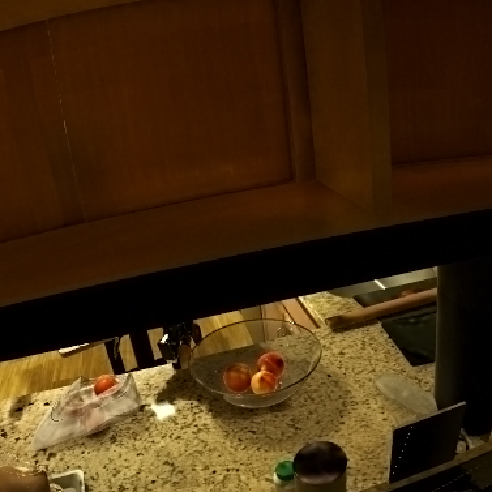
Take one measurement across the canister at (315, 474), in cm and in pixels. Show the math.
Real size ≈ 8.1 cm
Opposite edges: (293, 477), (346, 471)
Size in the image = √((346 − 293)² + (477 − 471)²) = 53 px
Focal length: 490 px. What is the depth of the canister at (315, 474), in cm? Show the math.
Depth = focal length × real size / size in the image = 490 × 8.1 / 53 = 74.9 cm
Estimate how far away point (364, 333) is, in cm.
128.0
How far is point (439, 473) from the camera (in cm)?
71.0
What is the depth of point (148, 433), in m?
1.019
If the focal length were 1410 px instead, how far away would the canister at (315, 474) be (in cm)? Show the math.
Depth = focal length × real size / size in the image = 1410 × 8.1 / 53 = 215.5 cm
